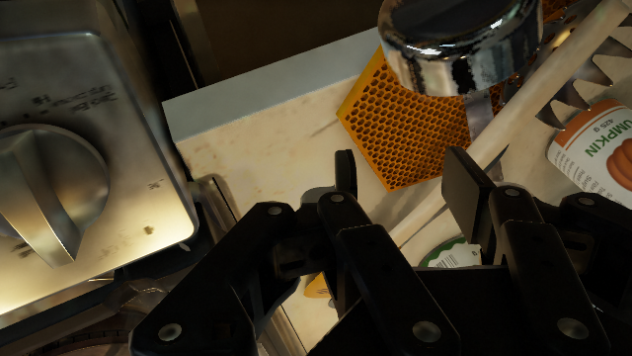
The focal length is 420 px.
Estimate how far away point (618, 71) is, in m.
0.345
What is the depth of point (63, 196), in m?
0.170
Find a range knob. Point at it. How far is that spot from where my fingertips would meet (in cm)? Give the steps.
Where the fingertips would meet: pixel (396, 170), depth ≈ 17.1 cm
Range knob: pixel (41, 192), depth ≈ 15.7 cm
Forward = object depth - fingertip depth = 15.7 - 17.1 = -1.4 cm
Right of the fingertips ≈ -13.6 cm
Down from the fingertips ≈ 0.9 cm
Straight-line distance = √(forward² + right² + down²) = √((-1.4)² + (-13.6)² + 0.9²) = 13.7 cm
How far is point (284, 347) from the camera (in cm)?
38.2
